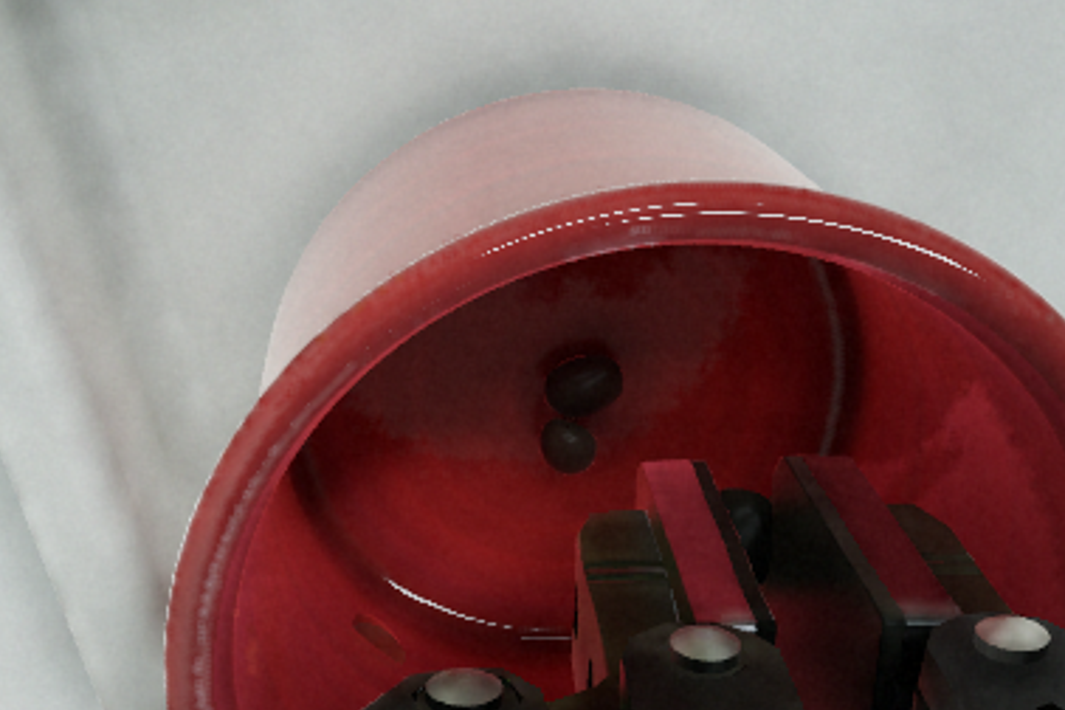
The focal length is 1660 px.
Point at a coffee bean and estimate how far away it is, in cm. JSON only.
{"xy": [604, 384], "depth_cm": 21.4}
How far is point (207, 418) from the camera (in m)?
0.22
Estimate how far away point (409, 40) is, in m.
0.20
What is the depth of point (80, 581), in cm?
20.5
